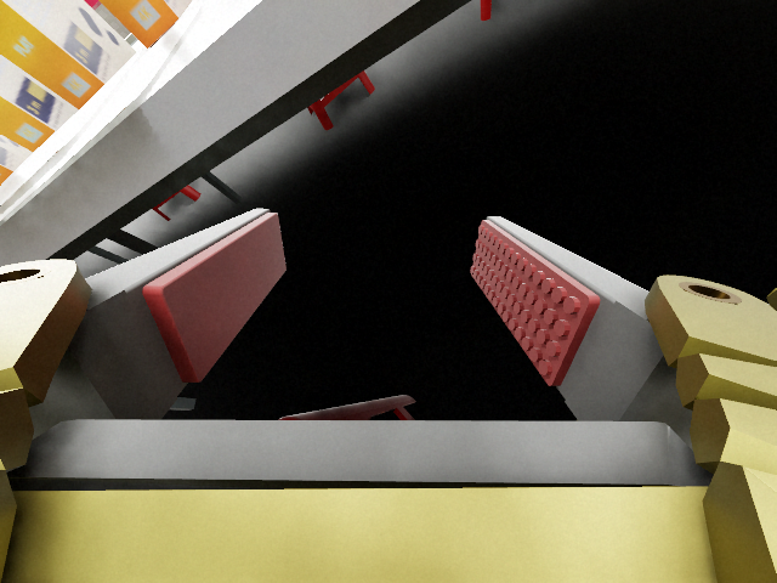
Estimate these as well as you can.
Prompt: I'm aiming for point (x=54, y=4): left or right from here?
Response: Point (x=54, y=4) lies to the gripper's left.

Prompt: What left-right shift would put the TCP in line with point (x=171, y=9)?
Response: The lateral offset of point (x=171, y=9) from the gripper fingertips is 18.6 cm to the left.

Prompt: In this image, is point (x=230, y=141) less than 46 cm from the tips of the fingers? Yes or no?
Response: yes

Prompt: In the camera's picture, would you move the gripper up or down to point at point (x=171, y=9)?
Response: In my own camera frame, to point at point (x=171, y=9) I have to go up.

Prompt: how far forward must the claw go to be level with point (x=54, y=4)
Response: Ignoring sideways offset, point (x=54, y=4) is ahead of the fingertips along the tool axis by 25.8 cm.

